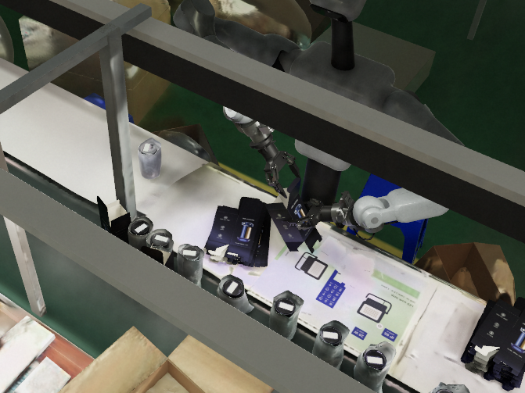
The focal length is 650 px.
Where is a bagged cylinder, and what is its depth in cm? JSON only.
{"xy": [288, 321], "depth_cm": 191.9}
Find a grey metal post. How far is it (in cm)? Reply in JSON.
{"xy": [124, 151], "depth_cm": 206.5}
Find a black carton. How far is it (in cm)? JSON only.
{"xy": [293, 234], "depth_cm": 209.5}
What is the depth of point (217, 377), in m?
1.727
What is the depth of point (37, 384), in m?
1.828
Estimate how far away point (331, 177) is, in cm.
231.2
